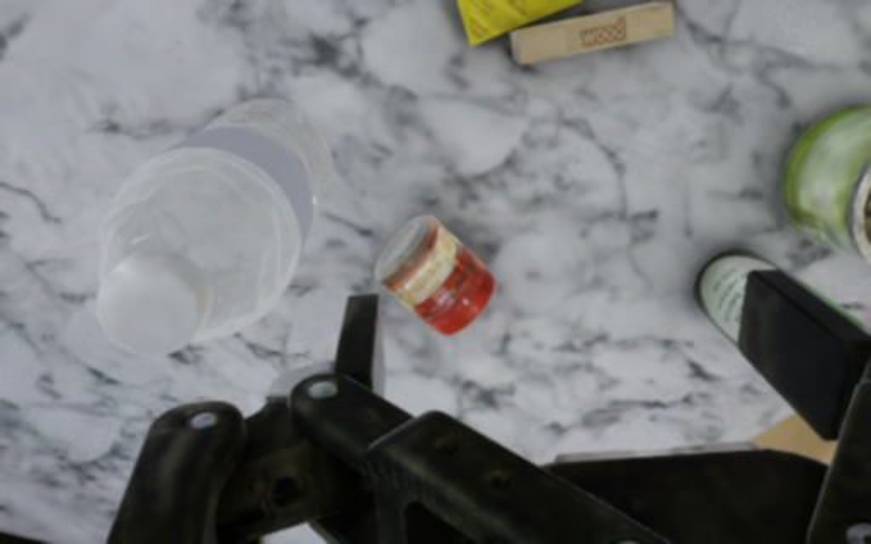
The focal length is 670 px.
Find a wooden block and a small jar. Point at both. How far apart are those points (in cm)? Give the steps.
Wooden block: at (521, 41), depth ~ 31.9 cm
Small jar: at (432, 276), depth ~ 34.0 cm
Offset in the image plane ~ 11.9 cm
Depth offset = 34.0 - 31.9 = 2.1 cm
Distance = sqrt(offset in the image plane**2 + depth offset**2) = sqrt(11.9**2 + 2.1**2) = 12.1 cm
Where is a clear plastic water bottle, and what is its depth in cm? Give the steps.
Pixel: (230, 206)
Edge pixels: (146, 163), (299, 258)
Size in the image = sqrt((299 - 146)**2 + (258 - 163)**2) = 180 px
Real size ~ 5.6 cm
Distance from the camera = focal length * real size / size in the image = 670 * 5.6 / 180 = 20.8 cm
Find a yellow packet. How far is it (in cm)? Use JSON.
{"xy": [482, 26], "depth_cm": 33.3}
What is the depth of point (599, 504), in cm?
7.7
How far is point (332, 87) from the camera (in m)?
0.346
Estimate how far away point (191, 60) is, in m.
0.338
